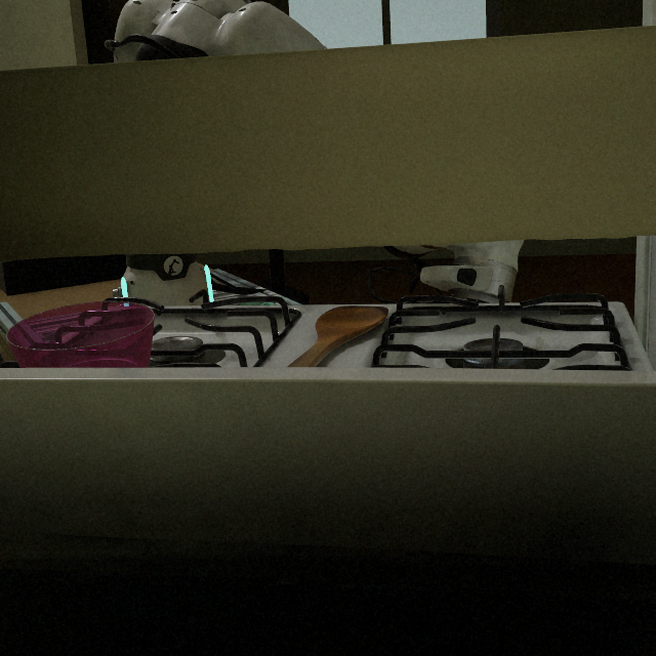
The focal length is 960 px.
[request] What's the depth of the spot at (50,413) in this frame?
[reply] About 56.5 centimeters.
[request] Next, the distance between the spot at (150,295) and the wooden spoon seen at (338,322).
[reply] approx 67.0 centimeters
[request] In this picture, how far from the camera is the spot at (6,598)?
[reply] I'd estimate 61.5 centimeters.
[request] quick check: the spot at (150,295) or the stove grate seen at (623,360) closer to cam?
[reply] The closer one is the stove grate seen at (623,360).
[request] How far is the spot at (425,526) from the stove grate seen at (623,360)?
[reply] Best guess: 34.1 centimeters.
[request] What is the Euclidean distance between the spot at (50,413) and the spot at (6,598)?
[reply] Roughly 14.0 centimeters.
[request] How far into the scene is the wooden spoon seen at (338,322), counting from the camera?
[reply] The camera is 100.8 centimeters from the wooden spoon seen at (338,322).
[request] Give the depth of the spot at (94,287) relative to the camera.
[reply] I'd estimate 219.8 centimeters.
